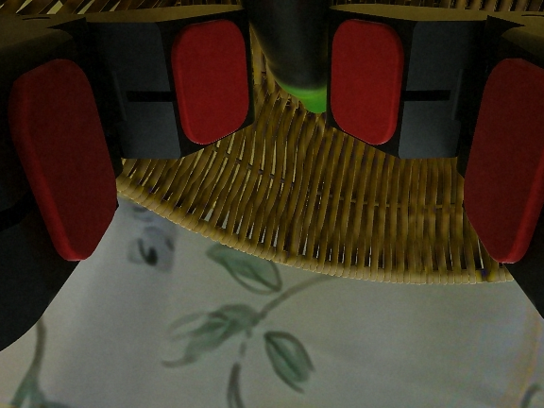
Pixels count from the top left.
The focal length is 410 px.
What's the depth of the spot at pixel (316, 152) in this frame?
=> Somewhere near 0.207 metres.
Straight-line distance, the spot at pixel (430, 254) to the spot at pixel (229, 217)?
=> Approximately 0.096 metres.
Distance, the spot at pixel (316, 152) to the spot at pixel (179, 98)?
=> Approximately 0.102 metres.
